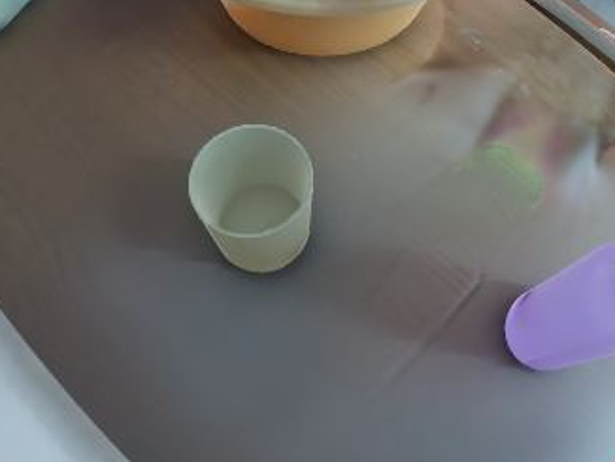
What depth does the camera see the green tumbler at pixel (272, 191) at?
45.9 centimetres
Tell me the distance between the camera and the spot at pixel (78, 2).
54.7 centimetres
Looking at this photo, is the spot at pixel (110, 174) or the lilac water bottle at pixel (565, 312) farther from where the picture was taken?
the spot at pixel (110, 174)
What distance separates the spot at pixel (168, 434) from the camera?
40.3 centimetres
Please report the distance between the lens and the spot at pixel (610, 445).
39.1 centimetres
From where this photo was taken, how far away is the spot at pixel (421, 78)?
50.5 centimetres
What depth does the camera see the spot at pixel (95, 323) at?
43.3 centimetres
